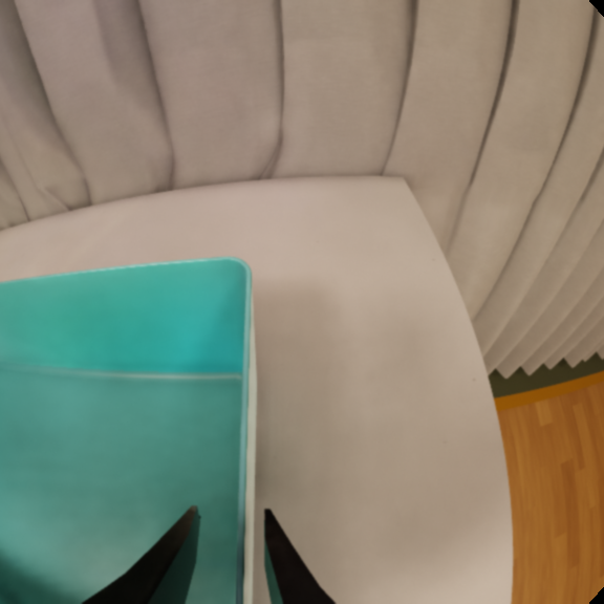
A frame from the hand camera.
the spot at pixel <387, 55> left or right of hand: Right.
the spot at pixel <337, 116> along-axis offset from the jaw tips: 24.2 cm.
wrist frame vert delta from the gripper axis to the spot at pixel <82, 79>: Up 28.0 cm.
